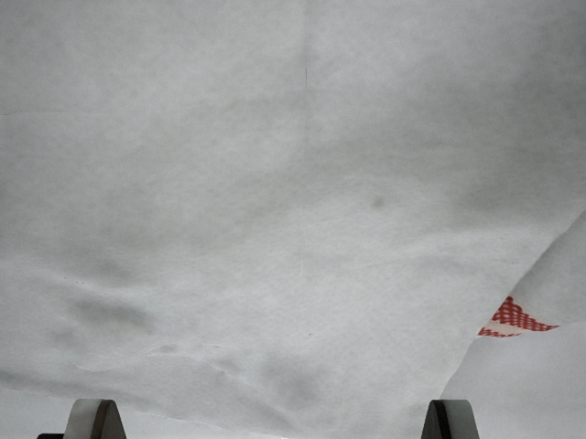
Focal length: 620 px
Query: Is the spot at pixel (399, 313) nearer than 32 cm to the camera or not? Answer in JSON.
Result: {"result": true}
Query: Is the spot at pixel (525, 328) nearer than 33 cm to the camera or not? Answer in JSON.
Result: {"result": true}
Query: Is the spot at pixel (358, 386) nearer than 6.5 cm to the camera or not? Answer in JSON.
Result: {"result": false}
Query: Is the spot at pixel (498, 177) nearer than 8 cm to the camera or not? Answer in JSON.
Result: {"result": false}
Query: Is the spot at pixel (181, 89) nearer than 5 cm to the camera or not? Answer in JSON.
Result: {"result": false}
